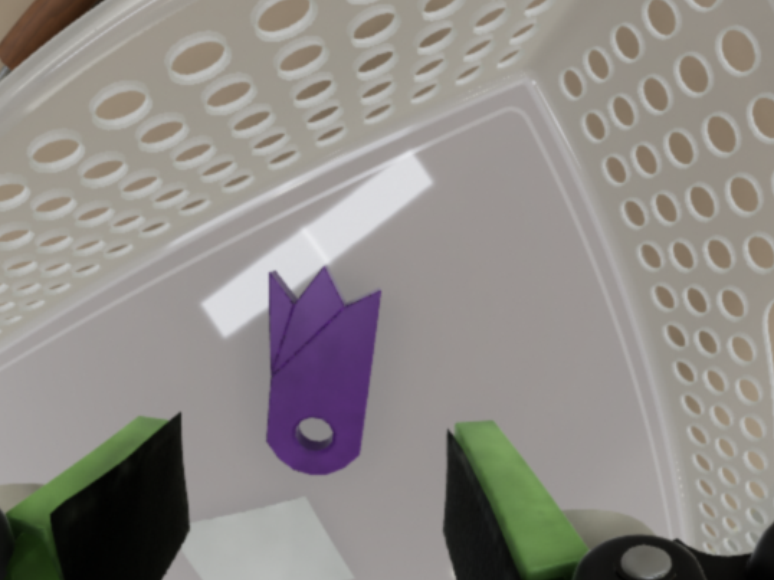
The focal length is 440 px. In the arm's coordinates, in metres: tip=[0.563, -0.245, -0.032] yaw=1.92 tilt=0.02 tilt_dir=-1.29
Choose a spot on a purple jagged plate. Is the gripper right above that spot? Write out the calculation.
Purple jagged plate: at (337, 359)
Going straight down, the gripper lands at: (328, 409)
Gap right in the picture: about 0.002 m
Gap up in the picture: about 0.013 m
Picture right, in the arm's axes = (cos(yaw), sin(yaw)) = (cos(1.92), sin(1.92)) = (-0.342, 0.940)
Picture up, in the arm's axes = (-sin(yaw), cos(yaw)) = (-0.940, -0.342)
Move = gap right * picture right + gap up * picture up = 0.002 * (-0.342, 0.940) + 0.013 * (-0.940, -0.342) = (-0.013, -0.003) m
Target = tip + move = (0.563, -0.245) + (-0.013, -0.003) = (0.550, -0.248) m
Length of the move = sqrt((-0.013)^2 + (-0.003)^2) = 0.013 m
Lined up (within 0.02 m)? 0.013 < 0.02, so yes
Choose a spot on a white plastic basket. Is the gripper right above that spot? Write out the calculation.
White plastic basket: at (491, 189)
Going straight down, the gripper lands at: (328, 409)
Gap right in the picture: about 0.041 m
Gap up in the picture: about 0.054 m
Picture right, in the arm's axes = (cos(yaw), sin(yaw)) = (cos(1.92), sin(1.92)) = (-0.342, 0.940)
Picture up, in the arm's axes = (-sin(yaw), cos(yaw)) = (-0.940, -0.342)
Move = gap right * picture right + gap up * picture up = 0.041 * (-0.342, 0.940) + 0.054 * (-0.940, -0.342) = (-0.065, 0.020) m
Target = tip + move = (0.563, -0.245) + (-0.065, 0.020) = (0.498, -0.225) m
Length of the move = sqrt((-0.065)^2 + 0.020^2) = 0.068 m
Lined up (within 0.02 m)? 0.068 >= 0.02, so no
